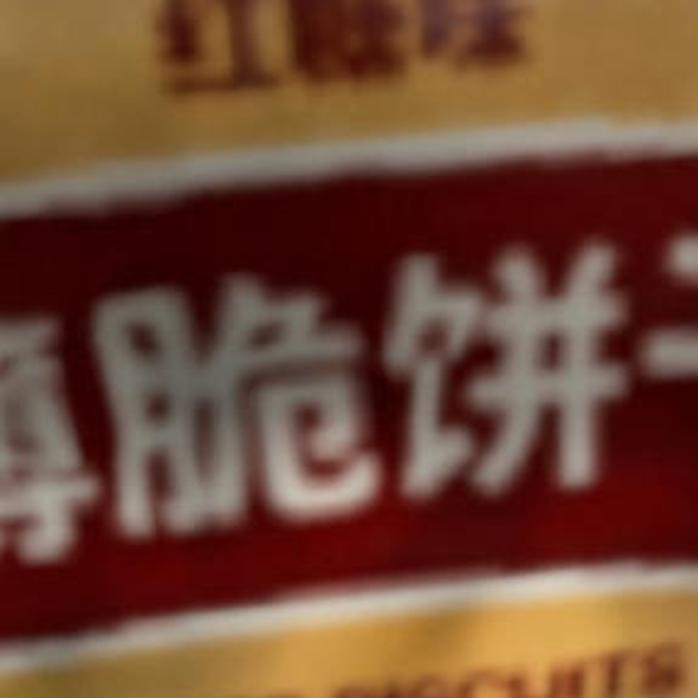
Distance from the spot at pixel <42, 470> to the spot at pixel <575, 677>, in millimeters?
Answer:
I'd say 32 millimeters.
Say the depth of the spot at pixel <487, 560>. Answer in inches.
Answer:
3.9 inches, roughly.
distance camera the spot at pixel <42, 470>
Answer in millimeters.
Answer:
It's about 96 millimeters away.
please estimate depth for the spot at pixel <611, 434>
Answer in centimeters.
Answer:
Looks like 9.8 centimeters.
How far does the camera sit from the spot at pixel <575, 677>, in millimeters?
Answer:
The depth is 103 millimeters.
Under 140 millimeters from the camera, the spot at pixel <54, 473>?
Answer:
Yes.
